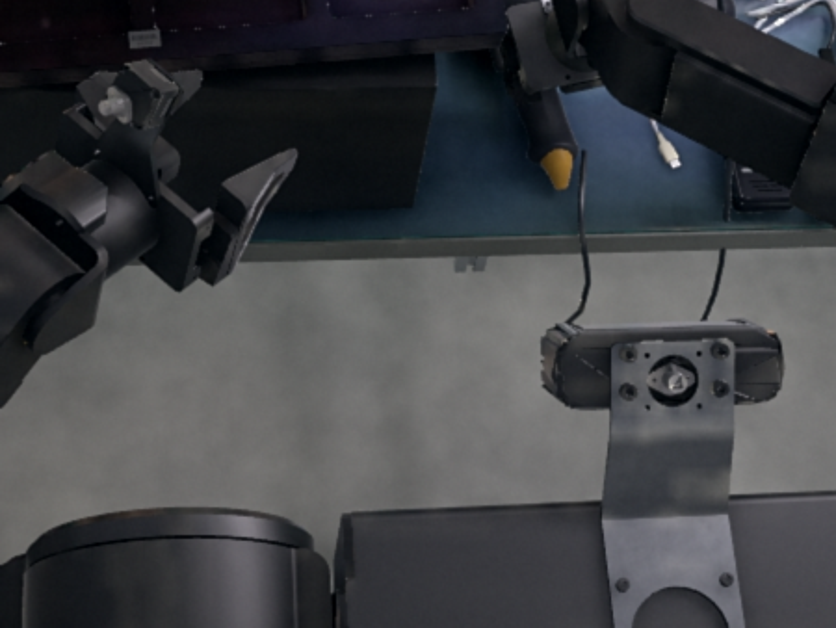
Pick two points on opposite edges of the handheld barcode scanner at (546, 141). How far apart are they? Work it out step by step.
Real size ≈ 3.8 cm
Opposite edges: (527, 149), (571, 132)
Size in pixels = √((571 - 527)² + (149 - 132)²) = 47 px
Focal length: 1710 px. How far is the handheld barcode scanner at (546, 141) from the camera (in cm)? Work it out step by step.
Distance from the camera = focal length · real size / size in pixels = 1710 · 3.8 / 47 = 138.3 cm
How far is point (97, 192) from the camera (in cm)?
89.2
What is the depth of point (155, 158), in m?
0.891
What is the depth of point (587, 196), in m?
1.388
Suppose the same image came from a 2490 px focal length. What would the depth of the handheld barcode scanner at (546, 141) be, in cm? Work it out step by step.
Distance from the camera = focal length · real size / size in pixels = 2490 · 3.8 / 47 = 201.3 cm
